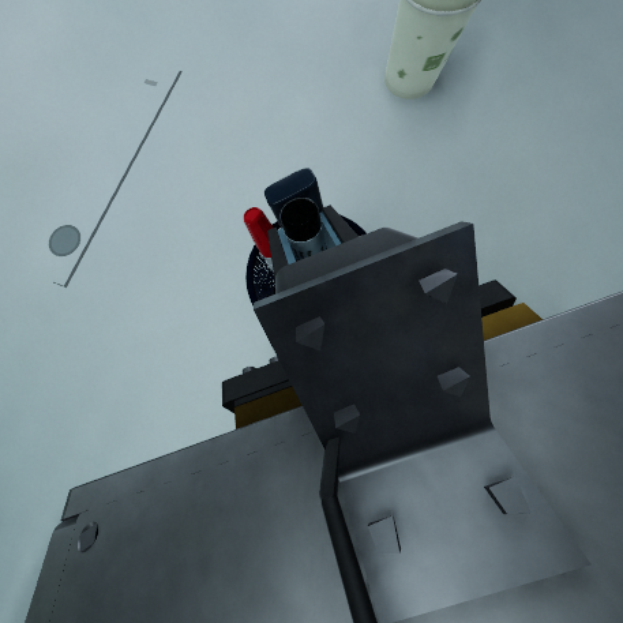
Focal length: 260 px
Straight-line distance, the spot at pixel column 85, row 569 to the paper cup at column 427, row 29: 0.385 meters.
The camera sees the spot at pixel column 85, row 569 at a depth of 0.049 meters.
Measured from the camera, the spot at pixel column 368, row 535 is 0.042 meters away.
